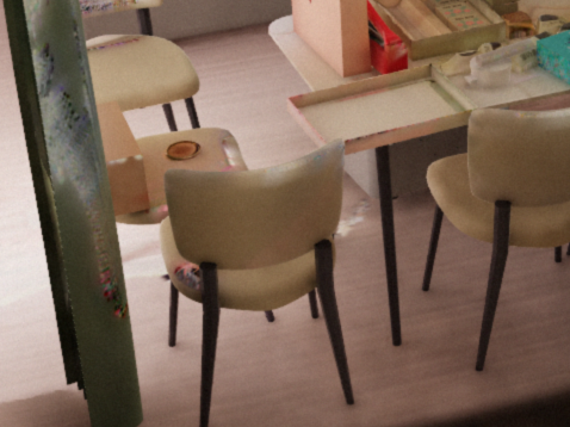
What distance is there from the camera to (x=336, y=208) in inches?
168.34

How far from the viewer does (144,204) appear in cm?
469.2

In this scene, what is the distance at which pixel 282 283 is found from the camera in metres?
4.337

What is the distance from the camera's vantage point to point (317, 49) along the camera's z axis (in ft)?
15.578

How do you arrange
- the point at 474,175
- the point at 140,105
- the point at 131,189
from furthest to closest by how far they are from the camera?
the point at 140,105, the point at 131,189, the point at 474,175

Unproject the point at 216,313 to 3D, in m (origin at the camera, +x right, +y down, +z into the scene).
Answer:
(-0.170, 0.247, 4.305)

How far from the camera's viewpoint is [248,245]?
13.805 feet

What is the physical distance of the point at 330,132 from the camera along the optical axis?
171.36 inches

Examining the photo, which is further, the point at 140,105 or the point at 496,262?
the point at 140,105

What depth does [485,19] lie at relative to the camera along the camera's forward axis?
4.800 meters

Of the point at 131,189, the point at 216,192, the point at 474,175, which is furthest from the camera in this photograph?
the point at 131,189

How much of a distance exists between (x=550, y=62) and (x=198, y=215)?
3.499 ft

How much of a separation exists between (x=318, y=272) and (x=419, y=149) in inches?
44.93

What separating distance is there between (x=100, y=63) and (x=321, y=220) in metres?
1.497

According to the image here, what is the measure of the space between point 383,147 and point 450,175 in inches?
11.20

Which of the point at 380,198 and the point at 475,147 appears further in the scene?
the point at 380,198

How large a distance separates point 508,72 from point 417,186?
3.202 feet

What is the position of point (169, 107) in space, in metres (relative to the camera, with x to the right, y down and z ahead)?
(-0.388, -0.356, 5.835)

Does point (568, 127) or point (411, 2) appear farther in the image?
point (411, 2)

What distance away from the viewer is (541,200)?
14.392 feet

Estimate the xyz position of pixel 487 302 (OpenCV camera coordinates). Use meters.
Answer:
(0.534, 0.235, 4.556)

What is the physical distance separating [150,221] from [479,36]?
1.030 metres

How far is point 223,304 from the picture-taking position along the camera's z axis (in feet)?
14.242
